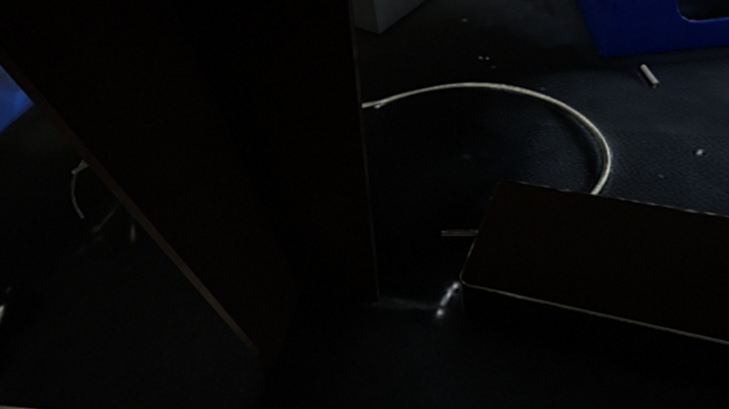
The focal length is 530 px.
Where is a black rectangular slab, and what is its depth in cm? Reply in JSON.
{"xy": [709, 275], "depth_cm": 27.3}
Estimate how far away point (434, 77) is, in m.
0.501
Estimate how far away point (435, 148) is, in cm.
43.2
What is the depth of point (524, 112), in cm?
44.4
